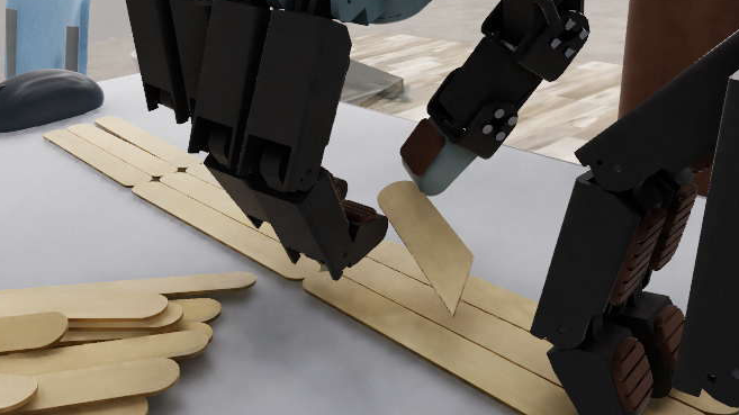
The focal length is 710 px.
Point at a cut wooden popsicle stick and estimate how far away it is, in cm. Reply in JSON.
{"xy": [405, 211], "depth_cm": 26.9}
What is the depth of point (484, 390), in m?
0.215
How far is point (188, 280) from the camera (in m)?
0.290
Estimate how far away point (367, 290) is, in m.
0.274
